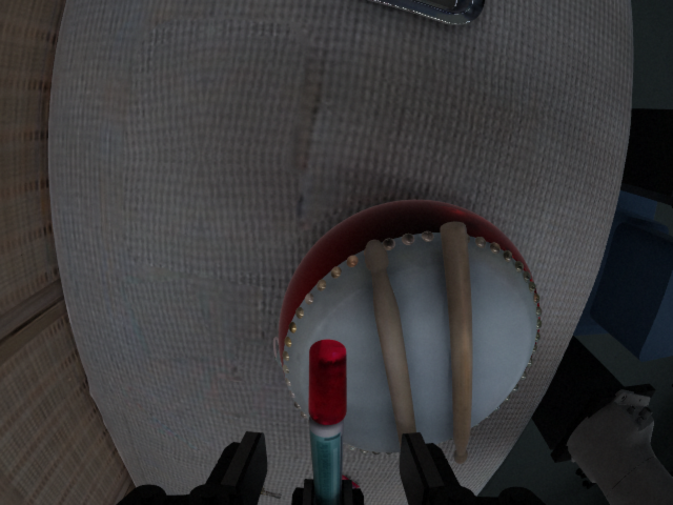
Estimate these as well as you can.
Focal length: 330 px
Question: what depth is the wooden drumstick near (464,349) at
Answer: roughly 8.1 in

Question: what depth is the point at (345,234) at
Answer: roughly 9.4 in

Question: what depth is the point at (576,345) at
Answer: roughly 23.8 in

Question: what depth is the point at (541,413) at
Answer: roughly 21.3 in

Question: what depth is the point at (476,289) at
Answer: roughly 8.2 in

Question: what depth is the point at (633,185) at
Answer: roughly 15.7 in

